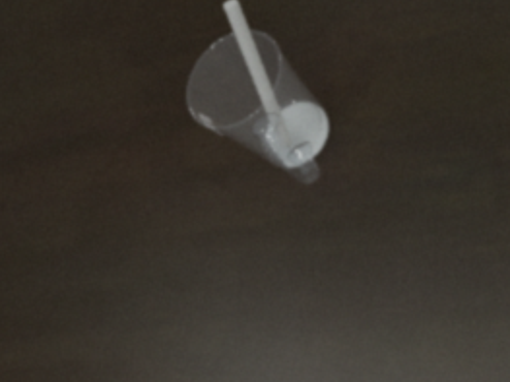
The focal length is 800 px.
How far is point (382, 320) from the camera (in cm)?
57.5
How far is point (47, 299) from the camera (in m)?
0.738
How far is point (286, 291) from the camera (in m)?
0.622
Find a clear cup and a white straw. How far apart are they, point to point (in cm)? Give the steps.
Clear cup: at (291, 119), depth: about 60.8 cm
White straw: at (245, 41), depth: about 60.1 cm
Gap across the image: about 6.8 cm
Depth gap = 60.8 - 60.1 = 0.7 cm
Distance = sqrt(gap across the image^2 + depth gap^2) = sqrt(6.8^2 + 0.7^2) = 6.8 cm
